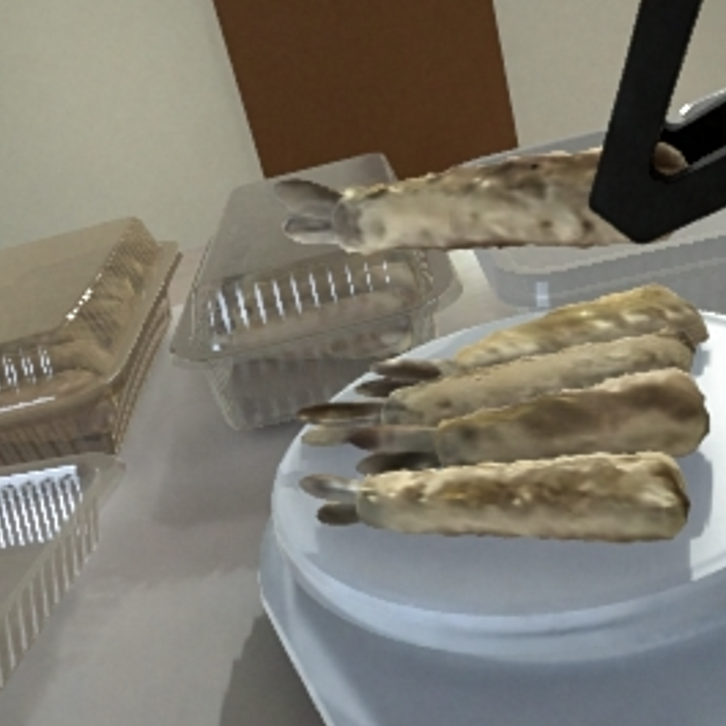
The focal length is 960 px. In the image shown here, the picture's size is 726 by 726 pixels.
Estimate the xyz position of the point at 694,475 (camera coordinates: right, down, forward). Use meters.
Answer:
(0.076, 0.026, 0.217)

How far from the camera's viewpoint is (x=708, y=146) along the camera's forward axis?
8.09 inches

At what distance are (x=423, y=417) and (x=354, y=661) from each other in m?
0.069

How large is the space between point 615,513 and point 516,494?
21 millimetres

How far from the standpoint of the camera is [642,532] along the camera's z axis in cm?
19.0

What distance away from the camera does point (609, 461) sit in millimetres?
204

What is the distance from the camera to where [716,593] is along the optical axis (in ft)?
0.611

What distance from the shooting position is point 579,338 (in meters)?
0.269

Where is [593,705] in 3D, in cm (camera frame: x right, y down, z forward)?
(4.5, 6.6, 18.6)

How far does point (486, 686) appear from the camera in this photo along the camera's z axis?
0.197 meters

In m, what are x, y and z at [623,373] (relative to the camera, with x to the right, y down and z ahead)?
(0.065, 0.003, 0.238)

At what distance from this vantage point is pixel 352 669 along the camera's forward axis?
0.211 meters

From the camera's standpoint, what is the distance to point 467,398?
25.3 cm

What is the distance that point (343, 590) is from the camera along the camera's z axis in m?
0.211
